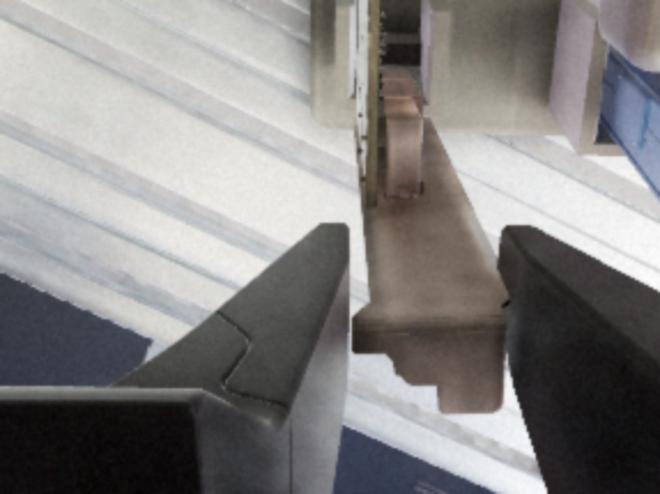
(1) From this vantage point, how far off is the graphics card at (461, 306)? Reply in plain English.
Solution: About 0.100 metres from the camera.
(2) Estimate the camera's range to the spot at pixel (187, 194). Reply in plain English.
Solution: That's 0.288 metres.
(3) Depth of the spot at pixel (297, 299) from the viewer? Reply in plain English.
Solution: Close to 0.079 metres.
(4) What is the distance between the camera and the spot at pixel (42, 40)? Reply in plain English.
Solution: About 0.264 metres from the camera.
